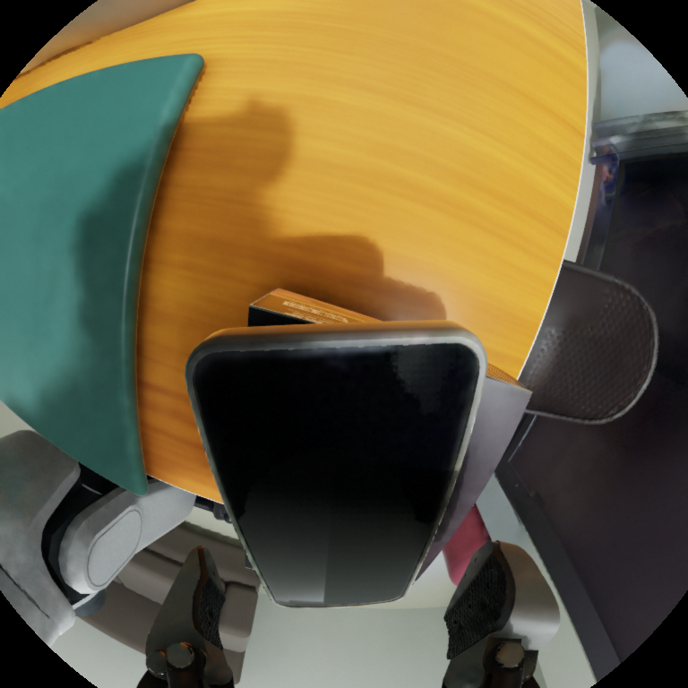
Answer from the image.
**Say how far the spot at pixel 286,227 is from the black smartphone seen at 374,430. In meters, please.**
0.108

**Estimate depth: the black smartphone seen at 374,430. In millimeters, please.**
73

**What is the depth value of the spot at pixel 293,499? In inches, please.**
3.2

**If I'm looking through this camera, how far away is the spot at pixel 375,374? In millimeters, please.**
67

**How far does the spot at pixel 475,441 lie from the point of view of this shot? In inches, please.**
3.6

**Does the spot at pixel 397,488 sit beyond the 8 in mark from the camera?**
No.

